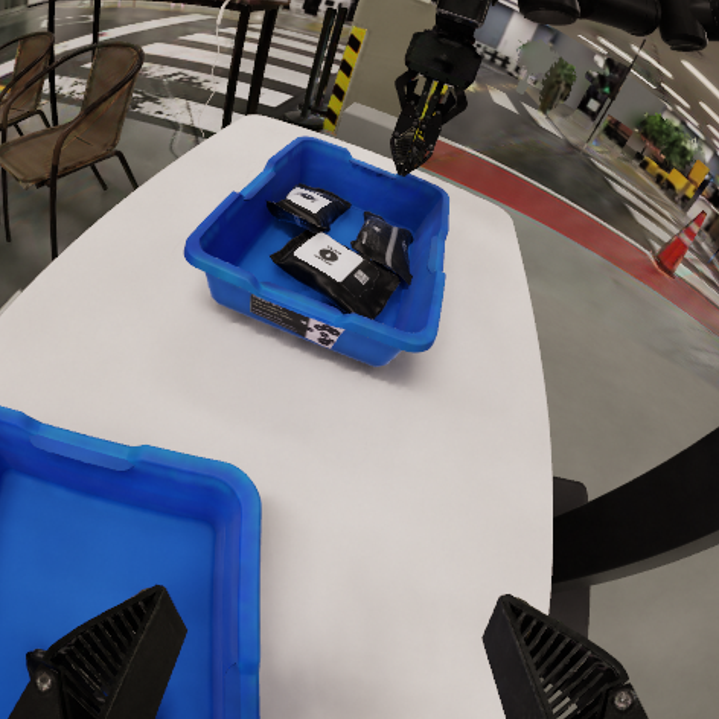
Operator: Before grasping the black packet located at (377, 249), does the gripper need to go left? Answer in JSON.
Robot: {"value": false}
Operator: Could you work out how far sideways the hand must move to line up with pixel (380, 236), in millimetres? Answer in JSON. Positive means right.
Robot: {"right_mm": 39}
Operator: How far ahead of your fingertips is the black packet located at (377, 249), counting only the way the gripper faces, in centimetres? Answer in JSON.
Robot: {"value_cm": 37.0}
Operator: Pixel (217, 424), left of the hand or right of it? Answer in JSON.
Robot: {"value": "left"}
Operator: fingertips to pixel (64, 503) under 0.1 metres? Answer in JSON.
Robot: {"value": false}
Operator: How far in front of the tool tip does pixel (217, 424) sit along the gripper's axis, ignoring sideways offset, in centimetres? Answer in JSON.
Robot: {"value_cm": 18.4}
